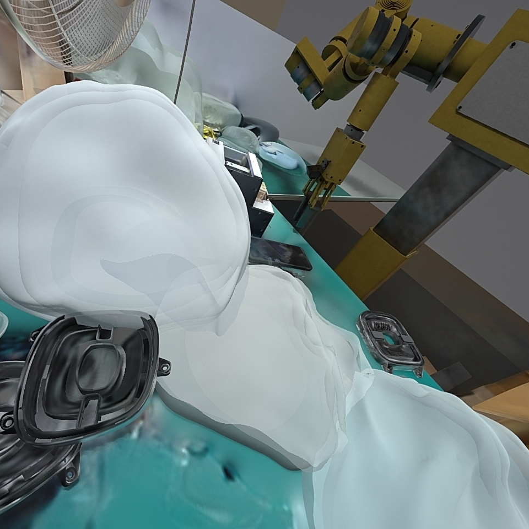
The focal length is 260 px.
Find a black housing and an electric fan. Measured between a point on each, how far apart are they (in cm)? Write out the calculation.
Black housing: at (88, 392), depth ≈ 24.2 cm
Electric fan: at (44, 62), depth ≈ 50.4 cm
Offset in the image plane ≈ 56.5 cm
Depth offset = 50.4 − 24.2 = 26.2 cm
Straight-line distance = √(offset in the image plane² + depth offset²) = √(56.5² + 26.2²) = 62.3 cm
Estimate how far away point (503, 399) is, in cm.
68.2
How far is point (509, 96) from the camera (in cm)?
62.0
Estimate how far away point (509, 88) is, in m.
0.617
